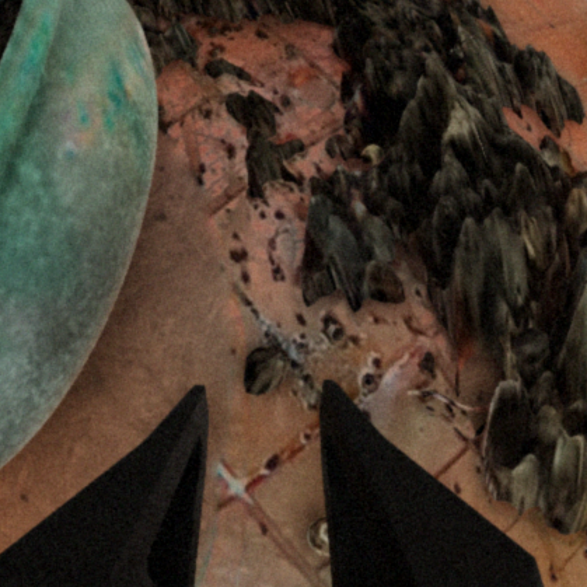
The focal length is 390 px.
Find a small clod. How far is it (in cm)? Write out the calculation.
Pixel: (265, 359)
Edge pixels: (266, 344), (266, 391)
Apparent size = 391 - 344 = 47 px
Physical size ≈ 1.8 cm
Distance from the camera = focal length × physical size / apparent size = 390 × 1.8 / 47 = 14.9 cm
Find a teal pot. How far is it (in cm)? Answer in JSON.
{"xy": [10, 293], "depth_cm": 7.0}
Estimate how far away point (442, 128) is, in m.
0.13
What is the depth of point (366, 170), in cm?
14.7
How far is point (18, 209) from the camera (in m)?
0.07
